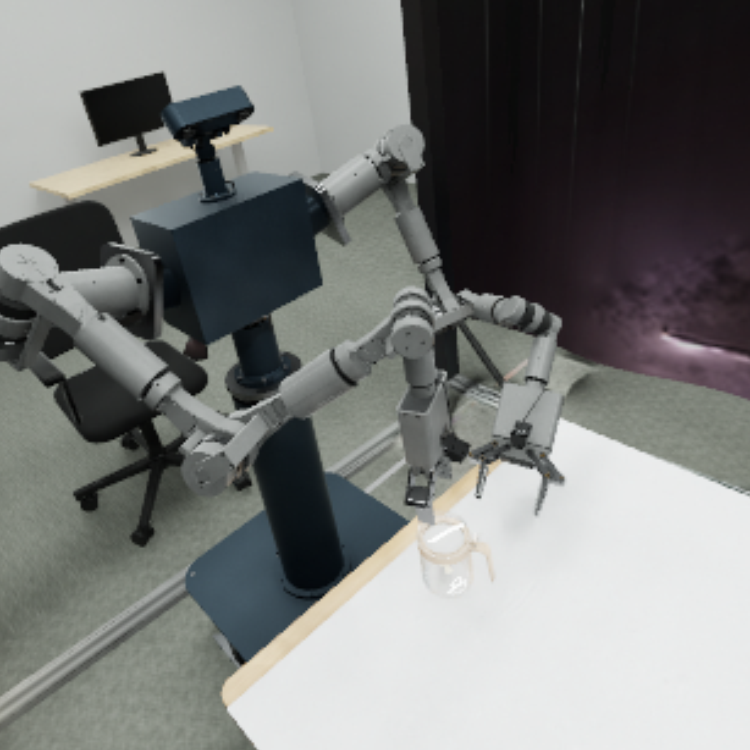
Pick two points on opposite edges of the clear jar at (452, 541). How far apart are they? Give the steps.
Real size ≈ 12.7 cm
Edge pixels: (447, 511), (462, 596)
Apparent size = sqrt((462 - 447)^2 + (596 - 511)^2) = 86 px
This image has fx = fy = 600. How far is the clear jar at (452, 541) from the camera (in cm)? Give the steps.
Depth = focal length * real size / apparent size = 600 * 12.7 / 86 = 88.6 cm
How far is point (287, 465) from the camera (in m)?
1.259
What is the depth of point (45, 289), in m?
0.778
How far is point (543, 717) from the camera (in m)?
0.743
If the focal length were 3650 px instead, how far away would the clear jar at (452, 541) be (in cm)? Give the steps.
Depth = focal length * real size / apparent size = 3650 * 12.7 / 86 = 539.0 cm
